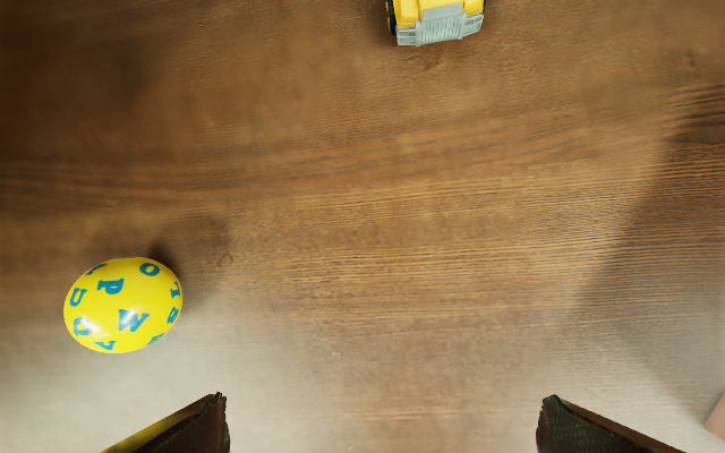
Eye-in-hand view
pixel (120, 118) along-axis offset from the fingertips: 20.6 centimetres.
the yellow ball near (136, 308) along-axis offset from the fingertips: 11.7 centimetres.
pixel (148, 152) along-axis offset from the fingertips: 19.6 centimetres.
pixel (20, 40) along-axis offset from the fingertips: 23.4 centimetres.
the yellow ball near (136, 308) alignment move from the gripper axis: 14.5 centimetres to the left and 2.4 centimetres down.
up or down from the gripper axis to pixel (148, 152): Up.
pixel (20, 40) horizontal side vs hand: Left.
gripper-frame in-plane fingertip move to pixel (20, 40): 30.9 centimetres to the left and 17.5 centimetres up.
